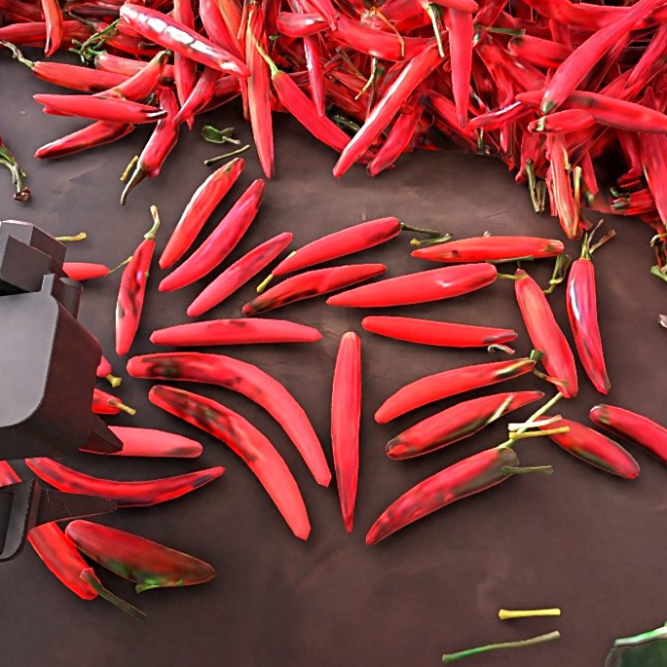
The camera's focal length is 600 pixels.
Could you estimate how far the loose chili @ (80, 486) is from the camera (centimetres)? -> 32.1
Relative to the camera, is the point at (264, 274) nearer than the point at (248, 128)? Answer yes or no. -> Yes.
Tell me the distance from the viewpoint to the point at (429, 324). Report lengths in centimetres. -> 39.6
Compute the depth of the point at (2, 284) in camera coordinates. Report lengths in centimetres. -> 19.8
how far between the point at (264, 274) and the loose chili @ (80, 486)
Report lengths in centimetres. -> 18.6
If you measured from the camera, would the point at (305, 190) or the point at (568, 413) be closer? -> point at (568, 413)
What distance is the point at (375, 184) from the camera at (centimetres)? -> 49.2
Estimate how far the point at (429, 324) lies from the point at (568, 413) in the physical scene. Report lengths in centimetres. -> 10.3
